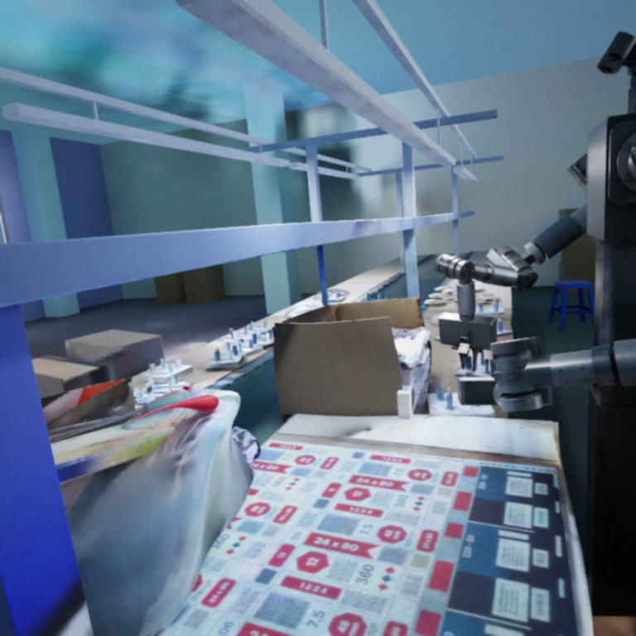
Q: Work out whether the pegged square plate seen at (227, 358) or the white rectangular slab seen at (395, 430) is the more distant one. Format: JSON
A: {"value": "pegged square plate"}
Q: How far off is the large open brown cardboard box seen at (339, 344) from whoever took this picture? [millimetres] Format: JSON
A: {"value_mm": 1170}
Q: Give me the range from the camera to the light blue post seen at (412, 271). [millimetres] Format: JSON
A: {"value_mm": 2332}
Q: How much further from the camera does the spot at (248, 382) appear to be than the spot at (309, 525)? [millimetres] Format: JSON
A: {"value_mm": 904}
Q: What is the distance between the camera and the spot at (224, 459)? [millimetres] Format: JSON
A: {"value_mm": 803}
